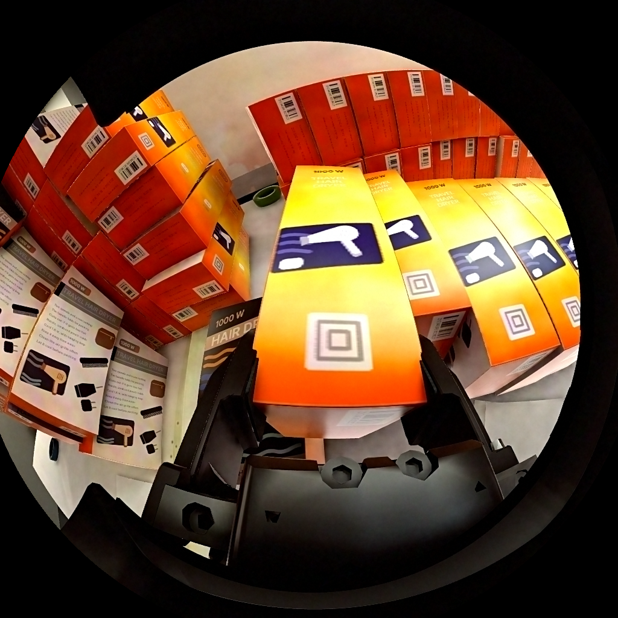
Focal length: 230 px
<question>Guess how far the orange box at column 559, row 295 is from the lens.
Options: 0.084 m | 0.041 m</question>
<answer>0.084 m</answer>
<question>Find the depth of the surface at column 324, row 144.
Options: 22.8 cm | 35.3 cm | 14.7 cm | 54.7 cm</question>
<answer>22.8 cm</answer>
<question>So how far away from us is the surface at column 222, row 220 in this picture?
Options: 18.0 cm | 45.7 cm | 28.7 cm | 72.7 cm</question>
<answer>28.7 cm</answer>
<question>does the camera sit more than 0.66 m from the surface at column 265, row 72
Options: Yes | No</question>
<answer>No</answer>
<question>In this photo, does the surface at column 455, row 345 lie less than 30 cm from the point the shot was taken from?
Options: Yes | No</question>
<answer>Yes</answer>
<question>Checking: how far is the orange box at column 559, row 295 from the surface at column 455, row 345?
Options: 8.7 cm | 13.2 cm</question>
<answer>8.7 cm</answer>
